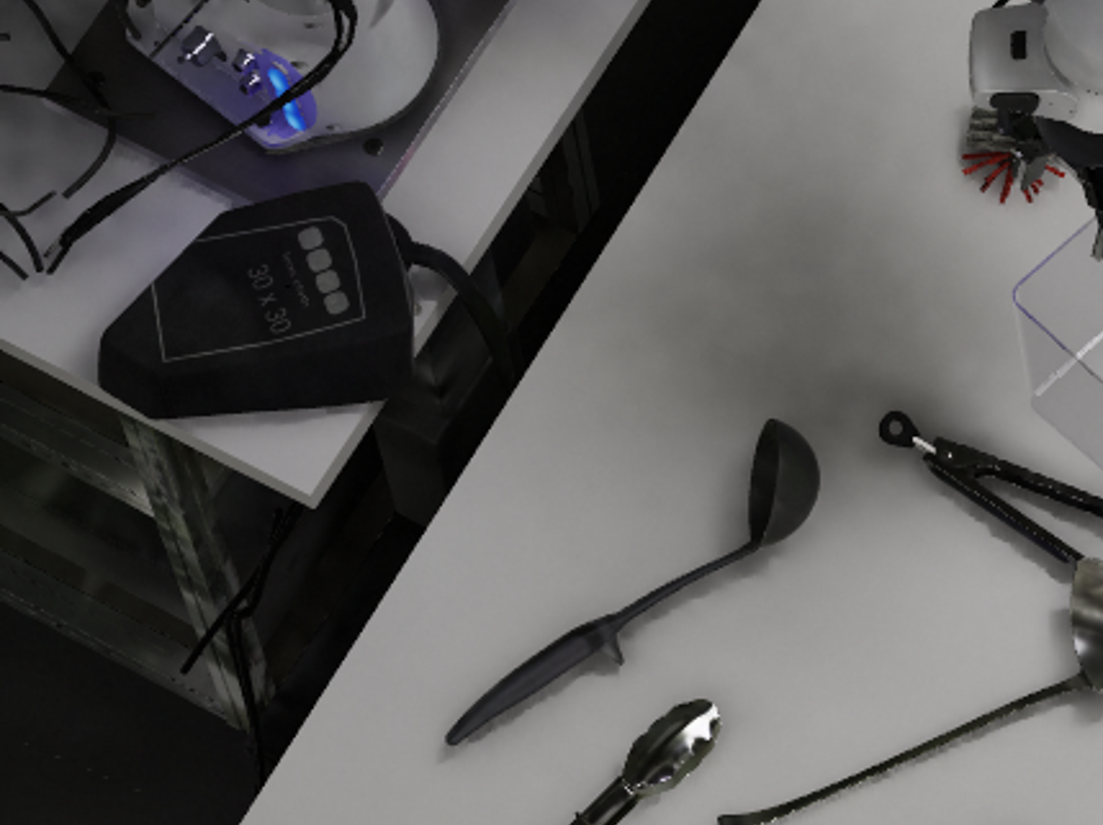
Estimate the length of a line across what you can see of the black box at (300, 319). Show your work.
True size ≈ 14.8 cm
Endpoints: (290, 195), (308, 408)
Apparent size = √((308 - 290)² + (408 - 195)²) = 214 px
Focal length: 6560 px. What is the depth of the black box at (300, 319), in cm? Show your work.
Depth = focal length · true size / apparent size = 6560 · 14.8 / 214 = 453.7 cm
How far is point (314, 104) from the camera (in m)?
4.560
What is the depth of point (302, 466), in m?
4.505
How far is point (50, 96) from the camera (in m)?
4.577
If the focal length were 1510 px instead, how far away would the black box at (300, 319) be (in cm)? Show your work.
Depth = focal length · true size / apparent size = 1510 · 14.8 / 214 = 104.4 cm
